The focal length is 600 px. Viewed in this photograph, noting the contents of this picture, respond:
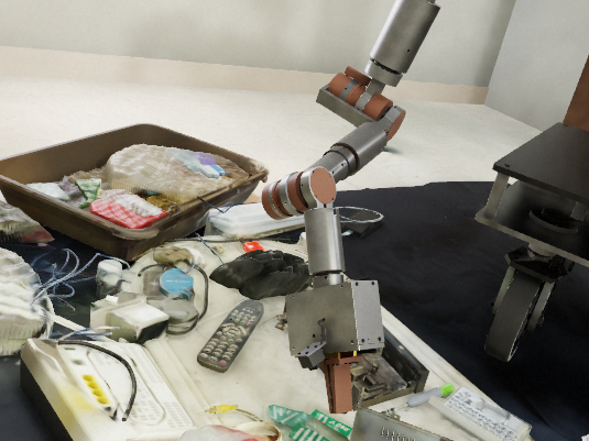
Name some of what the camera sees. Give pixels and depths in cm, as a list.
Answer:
- white router (69, 382): 78.9 cm
- black remote control (244, 312): 104.7 cm

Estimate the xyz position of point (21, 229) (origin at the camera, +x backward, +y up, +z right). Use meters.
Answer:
(-1.179, -0.016, -0.522)

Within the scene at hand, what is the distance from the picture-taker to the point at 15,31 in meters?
2.102

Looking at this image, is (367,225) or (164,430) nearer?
(164,430)

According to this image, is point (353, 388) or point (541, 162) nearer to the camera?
point (353, 388)

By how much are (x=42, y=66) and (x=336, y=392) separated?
188.6cm

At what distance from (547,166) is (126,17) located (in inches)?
69.90

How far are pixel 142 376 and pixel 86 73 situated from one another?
169.2 centimetres

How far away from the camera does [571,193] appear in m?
0.870

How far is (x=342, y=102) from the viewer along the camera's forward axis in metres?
1.038

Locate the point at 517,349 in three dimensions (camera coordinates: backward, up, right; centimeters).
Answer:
(-117.8, -25.9, 44.9)

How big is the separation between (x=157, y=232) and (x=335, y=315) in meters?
0.519

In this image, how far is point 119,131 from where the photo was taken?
5.193 feet

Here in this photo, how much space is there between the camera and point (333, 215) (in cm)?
78.9

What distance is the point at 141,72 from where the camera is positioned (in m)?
2.357

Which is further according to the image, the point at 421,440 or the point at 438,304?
the point at 438,304

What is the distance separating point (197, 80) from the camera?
8.138 feet

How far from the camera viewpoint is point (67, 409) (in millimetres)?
750
